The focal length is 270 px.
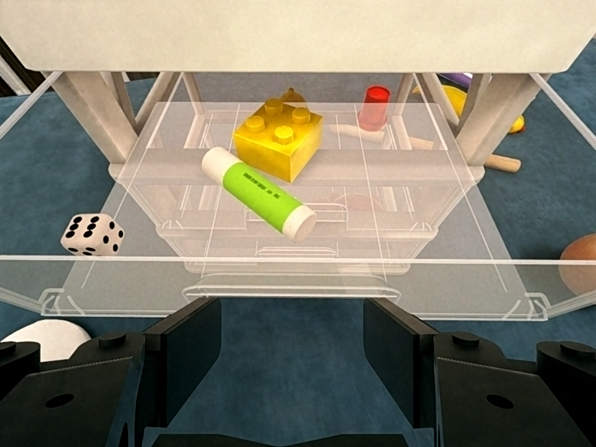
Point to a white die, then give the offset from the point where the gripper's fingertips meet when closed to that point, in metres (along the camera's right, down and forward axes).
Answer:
(98, 238), offset (-0.078, -0.032, 0.010)

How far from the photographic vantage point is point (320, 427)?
0.20m

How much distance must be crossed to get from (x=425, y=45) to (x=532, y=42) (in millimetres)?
37

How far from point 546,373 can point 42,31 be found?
0.553ft

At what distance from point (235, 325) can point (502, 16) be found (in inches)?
9.54

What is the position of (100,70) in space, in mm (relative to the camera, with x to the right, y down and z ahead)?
(-75, -58, 105)

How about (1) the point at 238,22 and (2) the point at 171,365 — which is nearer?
(2) the point at 171,365

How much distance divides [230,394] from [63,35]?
0.22 metres

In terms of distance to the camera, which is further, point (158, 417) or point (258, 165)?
point (258, 165)

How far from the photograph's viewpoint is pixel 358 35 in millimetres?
93

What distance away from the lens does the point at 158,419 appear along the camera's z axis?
2.56 inches

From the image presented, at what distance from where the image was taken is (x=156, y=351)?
0.07 metres

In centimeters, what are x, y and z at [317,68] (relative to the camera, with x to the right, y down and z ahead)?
(0.7, -5.8, 10.3)

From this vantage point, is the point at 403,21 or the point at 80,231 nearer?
the point at 403,21

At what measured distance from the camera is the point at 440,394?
0.03m

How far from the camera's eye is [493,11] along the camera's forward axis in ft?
0.28

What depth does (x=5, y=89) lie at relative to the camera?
2.402ft

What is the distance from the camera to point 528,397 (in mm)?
31
